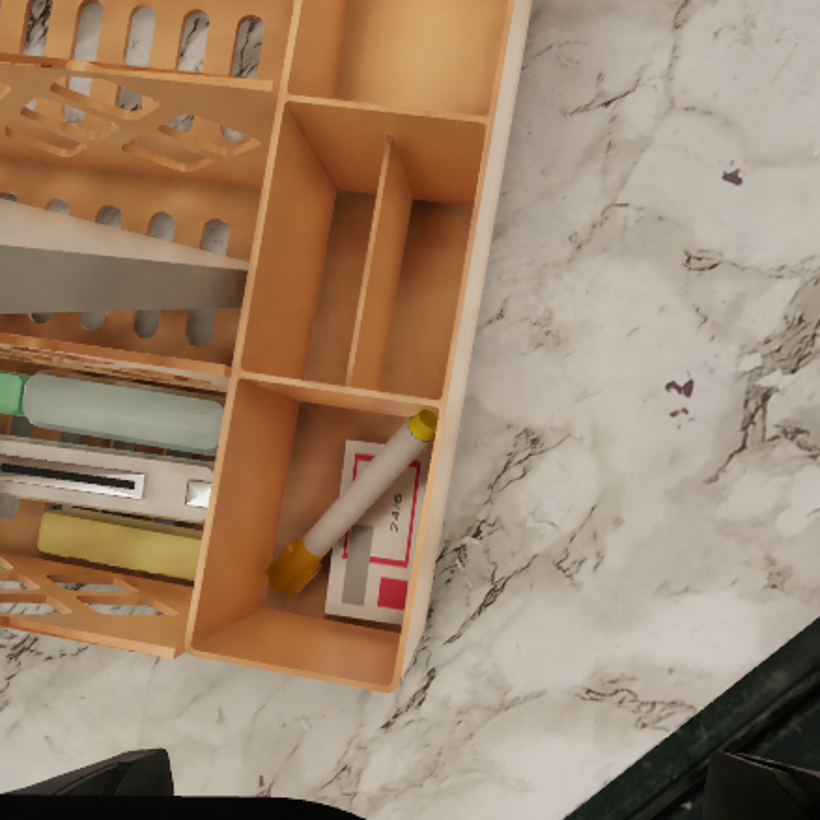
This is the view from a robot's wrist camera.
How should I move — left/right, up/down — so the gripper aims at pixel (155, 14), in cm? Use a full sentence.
In the wrist camera view, aligning the jaws with pixel (155, 14) takes a move of 9.9 cm left and 8.5 cm up.
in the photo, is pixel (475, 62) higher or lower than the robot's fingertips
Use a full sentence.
In the photo, pixel (475, 62) appears higher than the robot's fingertips.
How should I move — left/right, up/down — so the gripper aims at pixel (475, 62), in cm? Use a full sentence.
In the wrist camera view, aligning the jaws with pixel (475, 62) takes a move of 2.2 cm right and 7.4 cm up.
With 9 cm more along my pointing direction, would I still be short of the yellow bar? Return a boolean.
true
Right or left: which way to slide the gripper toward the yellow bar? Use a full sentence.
Compared with the jaws, the yellow bar is off to the left.
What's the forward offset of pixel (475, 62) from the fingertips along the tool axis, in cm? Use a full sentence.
Looking down the gripper's axis, the fingertips are behind pixel (475, 62) by 22.0 cm.
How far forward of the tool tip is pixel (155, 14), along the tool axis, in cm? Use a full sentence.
Depth-wise, along the approach, pixel (155, 14) lies in front of the fingers by 29.0 cm.
